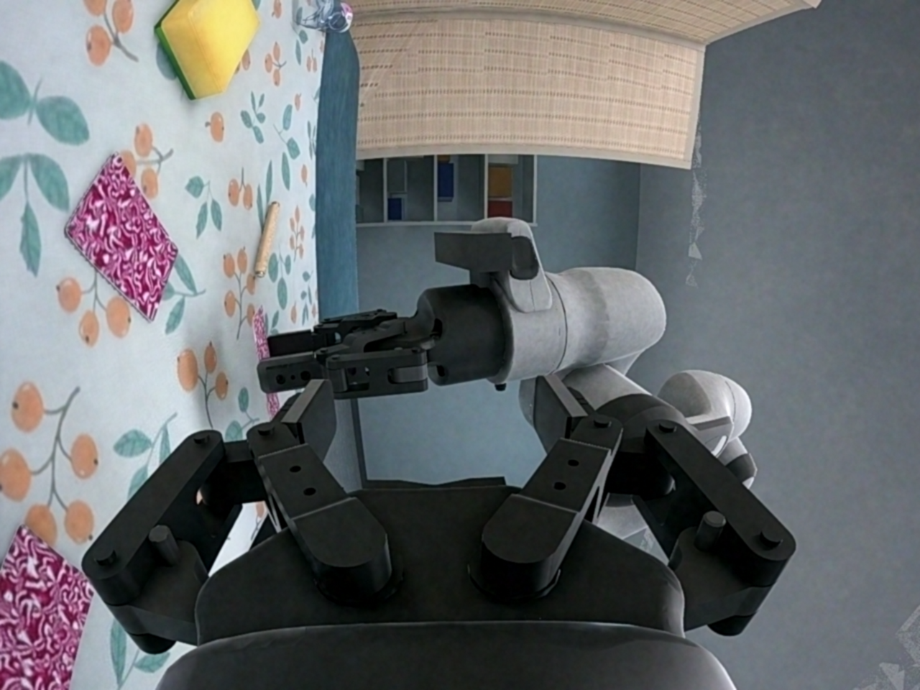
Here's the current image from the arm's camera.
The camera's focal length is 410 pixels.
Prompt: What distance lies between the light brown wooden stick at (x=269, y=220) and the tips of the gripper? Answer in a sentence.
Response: From the fingertips, the distance to the light brown wooden stick comes to 317 millimetres.

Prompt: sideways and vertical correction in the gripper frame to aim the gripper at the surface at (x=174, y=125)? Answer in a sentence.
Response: In the gripper frame, pointing the fingers straight at the surface at (x=174, y=125) calls for a shift of 172 millimetres to the left and 146 millimetres up.

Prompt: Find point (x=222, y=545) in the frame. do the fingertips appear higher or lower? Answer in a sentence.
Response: In the frame, the fingertips appear higher than point (x=222, y=545).

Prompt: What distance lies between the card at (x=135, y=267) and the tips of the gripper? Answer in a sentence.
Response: From the fingertips, the distance to the card at (x=135, y=267) comes to 186 millimetres.

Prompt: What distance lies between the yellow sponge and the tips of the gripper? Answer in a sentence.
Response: From the fingertips, the distance to the yellow sponge comes to 254 millimetres.

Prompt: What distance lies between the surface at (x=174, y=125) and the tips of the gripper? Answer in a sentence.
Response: From the fingertips, the distance to the surface at (x=174, y=125) comes to 247 millimetres.

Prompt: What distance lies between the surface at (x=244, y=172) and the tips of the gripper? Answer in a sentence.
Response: From the fingertips, the distance to the surface at (x=244, y=172) comes to 302 millimetres.

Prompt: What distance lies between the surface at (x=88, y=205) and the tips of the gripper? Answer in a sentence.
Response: From the fingertips, the distance to the surface at (x=88, y=205) comes to 193 millimetres.

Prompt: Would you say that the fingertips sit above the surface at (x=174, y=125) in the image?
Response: No.

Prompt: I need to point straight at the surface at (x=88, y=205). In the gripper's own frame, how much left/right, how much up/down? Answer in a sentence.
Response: To center the surface at (x=88, y=205) on the tool axis, the gripper moves 170 millimetres to the left and 90 millimetres up.

